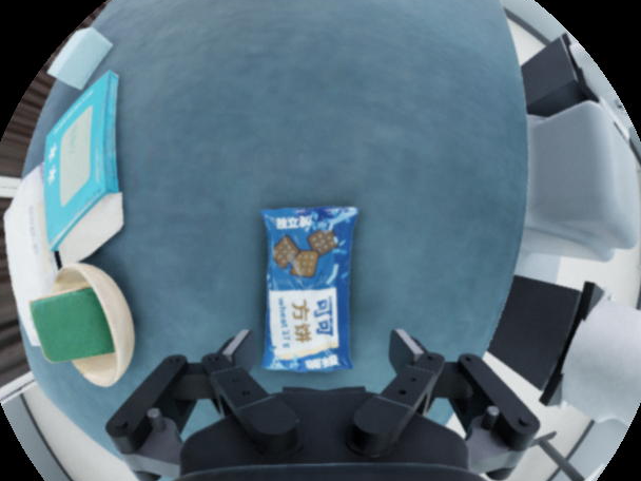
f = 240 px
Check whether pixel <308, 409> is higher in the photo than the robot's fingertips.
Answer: No.
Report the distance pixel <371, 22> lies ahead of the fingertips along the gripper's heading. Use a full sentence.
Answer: The axial distance from the jaws to pixel <371, 22> is 2.2 cm.
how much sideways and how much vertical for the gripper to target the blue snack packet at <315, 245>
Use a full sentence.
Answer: The end effector points straight at the blue snack packet at <315, 245> after shifting 0.4 cm left and 6.1 cm up.
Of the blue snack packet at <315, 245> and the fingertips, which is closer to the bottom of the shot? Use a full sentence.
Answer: The fingertips are closer to the bottom edge than the blue snack packet at <315, 245>.
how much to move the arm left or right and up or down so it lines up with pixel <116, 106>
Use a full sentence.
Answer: In its own frame, the gripper should go toward pixel <116, 106> by 21.8 cm left and 22.0 cm up.
